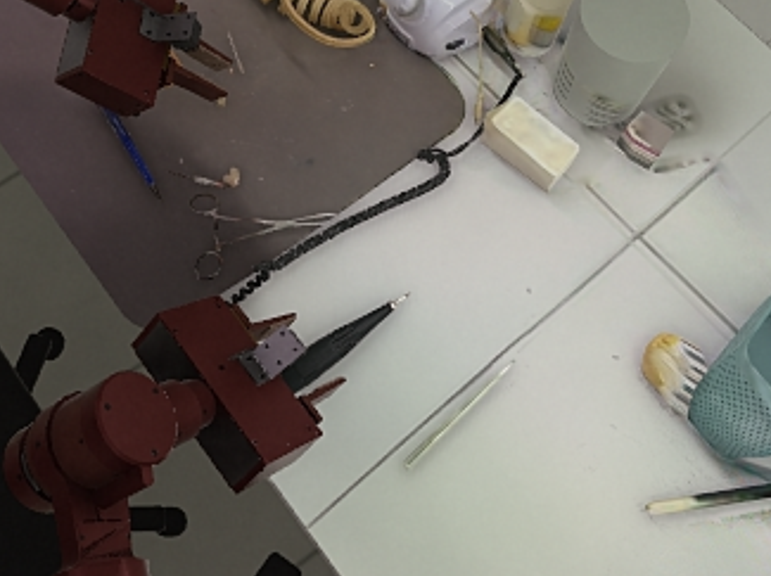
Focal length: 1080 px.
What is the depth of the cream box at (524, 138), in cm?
102.3
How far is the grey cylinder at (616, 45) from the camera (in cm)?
98.7
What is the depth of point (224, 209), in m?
1.021
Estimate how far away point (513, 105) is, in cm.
102.8
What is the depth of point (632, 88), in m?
0.989
